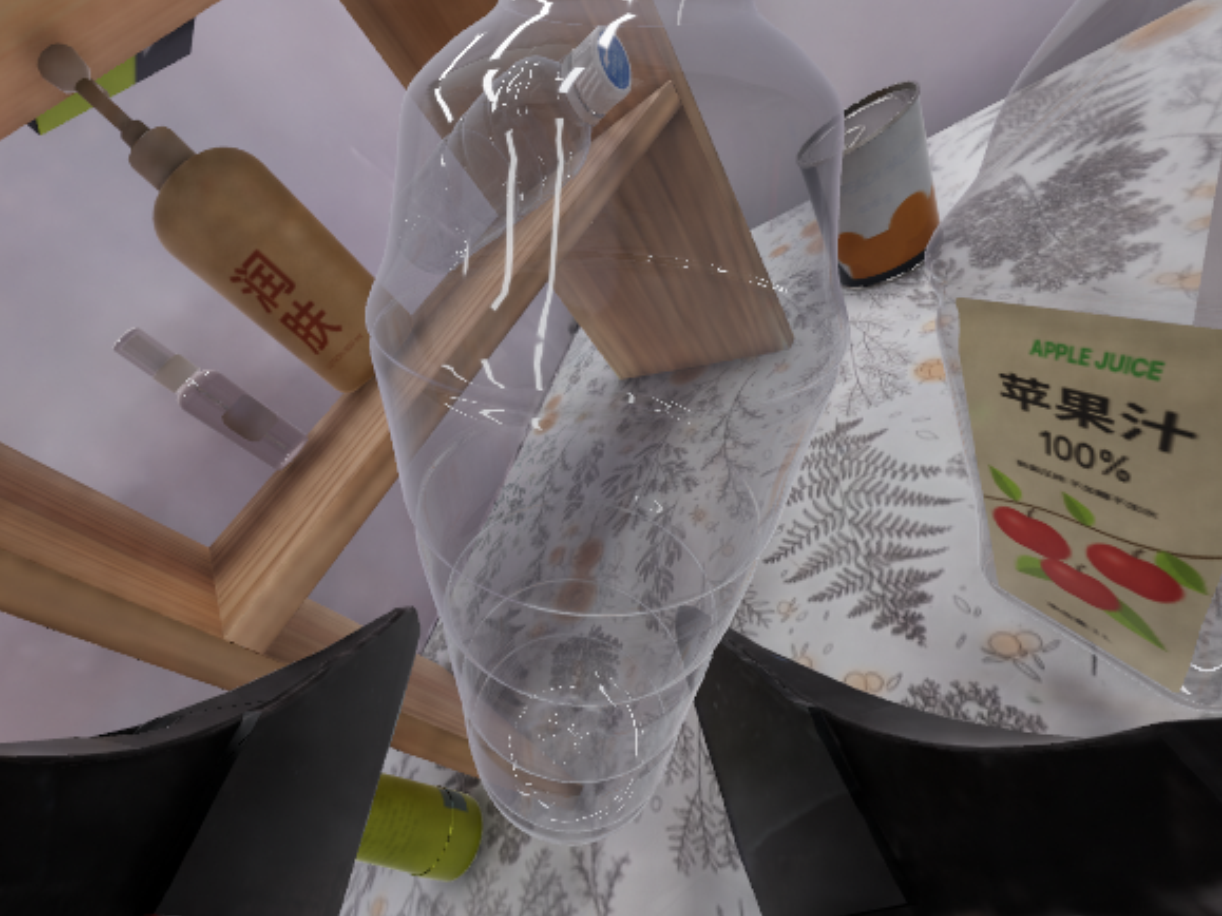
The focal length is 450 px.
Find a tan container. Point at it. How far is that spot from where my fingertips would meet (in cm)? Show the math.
Where the fingertips would meet: at (546, 592), depth: about 14.0 cm
Tan container: at (233, 216), depth: about 24.4 cm
Ahead = object depth - fingertip depth = 24.4 - 14.0 = 10.4 cm
Right of the fingertips: about -17.1 cm
Down from the fingertips: about -17.9 cm
Distance = sqrt(ahead^2 + right^2 + down^2) = sqrt(10.4^2 + (-17.1)^2 + (-17.9)^2) = 26.9 cm
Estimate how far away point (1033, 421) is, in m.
0.114
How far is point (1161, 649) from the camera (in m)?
0.135
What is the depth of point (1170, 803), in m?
0.033
